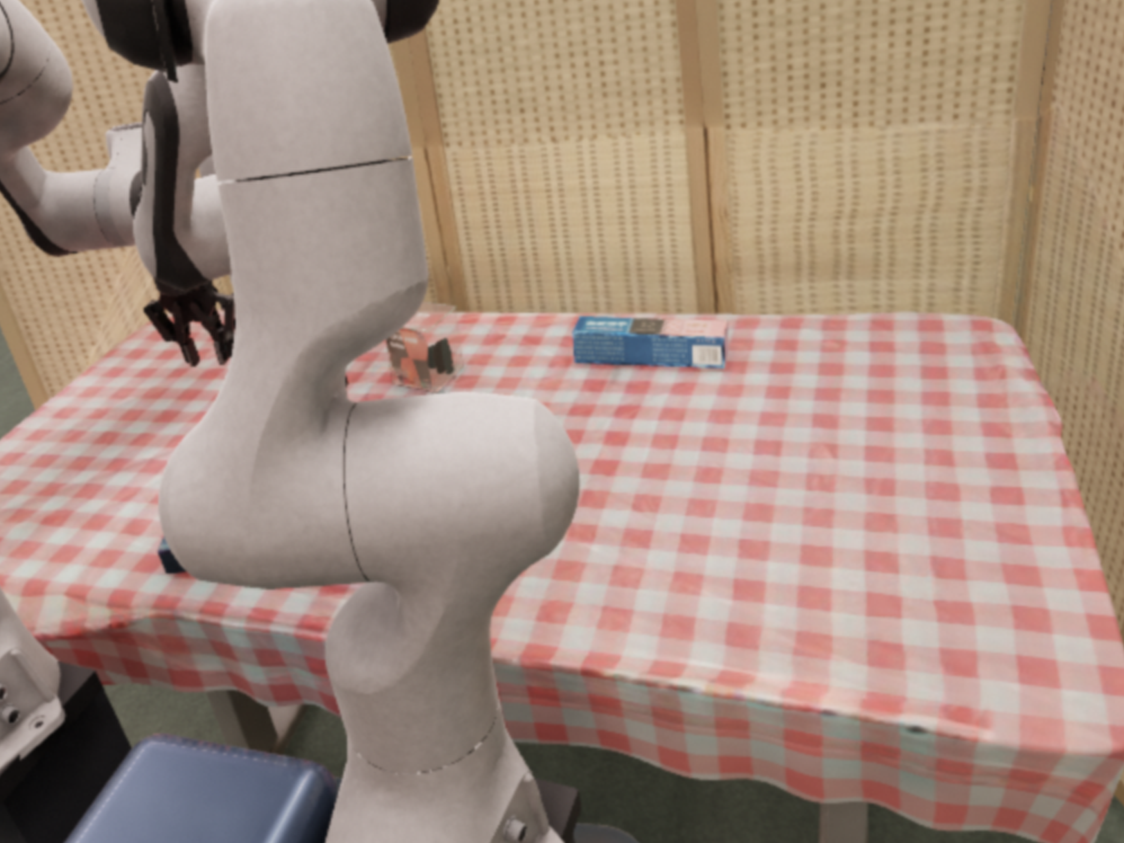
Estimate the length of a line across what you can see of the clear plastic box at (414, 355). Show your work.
True size ≈ 10.4 cm
Edges: (388, 359), (460, 348)
Size in pixels = √((460 − 388)² + (359 − 348)²) = 73 px
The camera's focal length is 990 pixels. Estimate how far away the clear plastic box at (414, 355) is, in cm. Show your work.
Distance from the camera = focal length × true size ÷ size in pixels = 990 × 10.4 ÷ 73 = 141.0 cm
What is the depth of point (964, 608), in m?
0.915
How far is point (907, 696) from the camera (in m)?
0.841
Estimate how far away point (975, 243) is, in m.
1.622
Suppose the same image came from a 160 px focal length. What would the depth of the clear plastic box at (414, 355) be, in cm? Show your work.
Distance from the camera = focal length × true size ÷ size in pixels = 160 × 10.4 ÷ 73 = 22.8 cm
